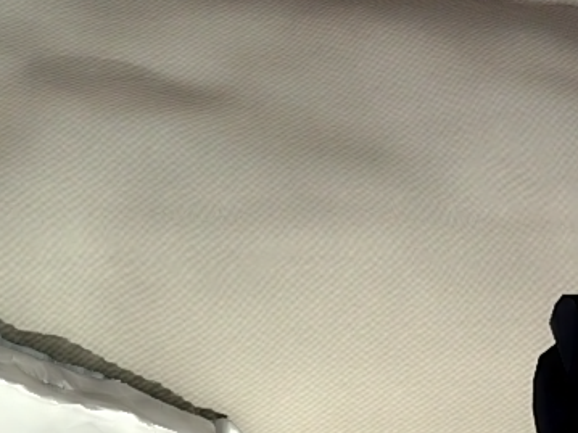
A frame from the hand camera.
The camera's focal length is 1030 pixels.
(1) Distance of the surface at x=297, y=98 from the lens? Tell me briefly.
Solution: It's roughly 52.2 centimetres from the lens.
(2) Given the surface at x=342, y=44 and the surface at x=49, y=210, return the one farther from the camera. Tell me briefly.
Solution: The surface at x=342, y=44 is deeper.
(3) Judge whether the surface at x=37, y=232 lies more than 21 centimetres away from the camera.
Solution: Yes
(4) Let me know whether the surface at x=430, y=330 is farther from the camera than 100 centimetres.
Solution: No
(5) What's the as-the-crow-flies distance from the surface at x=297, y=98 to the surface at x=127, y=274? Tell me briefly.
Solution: I get 13.2 centimetres.
